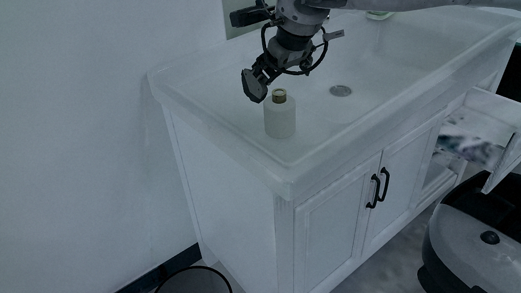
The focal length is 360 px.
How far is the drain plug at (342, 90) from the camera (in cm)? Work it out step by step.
Physical size ≈ 6.9 cm
Opposite edges: (329, 90), (351, 90)
Size in pixels = 351 − 329 = 22 px
Depth = focal length × physical size ÷ size in pixels = 360 × 6.9 ÷ 22 = 112.9 cm
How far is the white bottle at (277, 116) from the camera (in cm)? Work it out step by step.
Physical size ≈ 6.4 cm
Opposite edges: (264, 116), (295, 116)
Size in pixels = 295 − 264 = 31 px
Depth = focal length × physical size ÷ size in pixels = 360 × 6.4 ÷ 31 = 74.3 cm
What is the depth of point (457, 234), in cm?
106.9
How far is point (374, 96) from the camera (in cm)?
110.7
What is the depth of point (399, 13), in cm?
128.3
